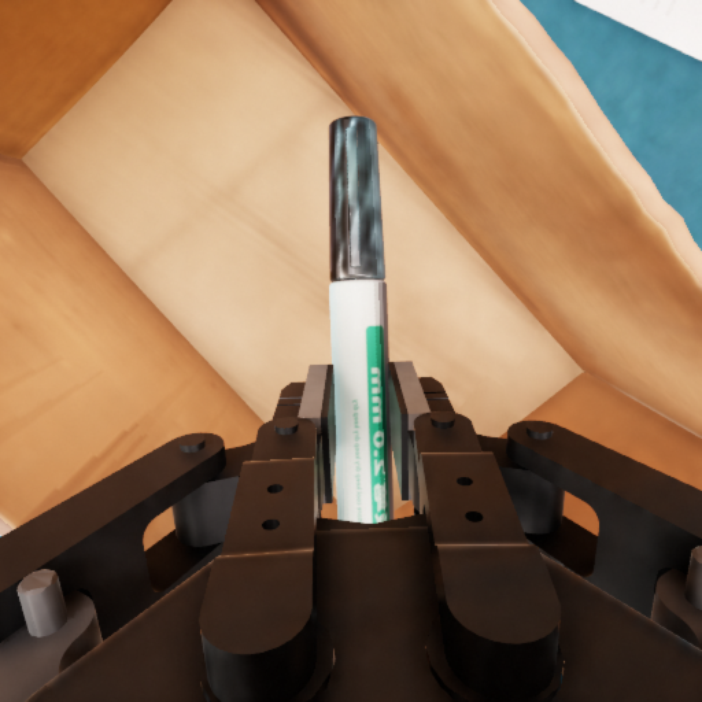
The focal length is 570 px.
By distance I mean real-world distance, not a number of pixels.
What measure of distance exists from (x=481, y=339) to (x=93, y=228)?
0.172 meters

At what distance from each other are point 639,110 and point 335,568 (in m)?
0.231

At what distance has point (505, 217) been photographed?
0.173m

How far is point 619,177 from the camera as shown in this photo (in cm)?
10.2

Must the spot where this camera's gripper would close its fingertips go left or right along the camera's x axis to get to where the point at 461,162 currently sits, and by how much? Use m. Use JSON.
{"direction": "right", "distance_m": 0.030}

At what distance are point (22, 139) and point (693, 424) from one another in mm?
257

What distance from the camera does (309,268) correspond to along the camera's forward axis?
0.244 metres

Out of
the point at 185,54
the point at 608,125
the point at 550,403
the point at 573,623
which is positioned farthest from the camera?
the point at 550,403

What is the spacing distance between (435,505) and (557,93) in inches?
2.88

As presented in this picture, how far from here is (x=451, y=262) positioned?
243 mm

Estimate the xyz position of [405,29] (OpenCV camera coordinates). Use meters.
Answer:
(0.012, -0.073, 0.130)

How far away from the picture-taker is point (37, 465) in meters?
0.136

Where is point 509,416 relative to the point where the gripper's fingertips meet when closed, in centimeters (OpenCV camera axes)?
(6.9, 1.5, 10.4)

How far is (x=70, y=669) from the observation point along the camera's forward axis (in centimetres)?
6.6

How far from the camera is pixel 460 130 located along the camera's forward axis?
150 mm

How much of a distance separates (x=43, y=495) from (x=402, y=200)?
169 millimetres

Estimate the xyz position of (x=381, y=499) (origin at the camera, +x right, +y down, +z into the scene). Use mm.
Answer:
(8, 40, 154)

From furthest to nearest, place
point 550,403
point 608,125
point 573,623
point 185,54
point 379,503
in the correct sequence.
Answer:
point 550,403, point 185,54, point 379,503, point 608,125, point 573,623

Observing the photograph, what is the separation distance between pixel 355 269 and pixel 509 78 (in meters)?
0.060

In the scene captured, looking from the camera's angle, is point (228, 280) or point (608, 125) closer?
point (608, 125)

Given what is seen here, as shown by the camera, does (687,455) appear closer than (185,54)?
Yes

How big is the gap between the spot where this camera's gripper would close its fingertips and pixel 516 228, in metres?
0.071

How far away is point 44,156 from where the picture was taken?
0.763 feet

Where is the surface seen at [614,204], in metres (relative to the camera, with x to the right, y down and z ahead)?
(0.051, -0.028, 0.110)

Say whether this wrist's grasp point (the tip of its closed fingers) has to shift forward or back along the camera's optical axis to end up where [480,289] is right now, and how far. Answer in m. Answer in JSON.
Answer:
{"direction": "forward", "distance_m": 0.089}

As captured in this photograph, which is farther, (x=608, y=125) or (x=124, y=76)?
(x=124, y=76)

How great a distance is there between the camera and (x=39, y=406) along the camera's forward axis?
0.149 meters
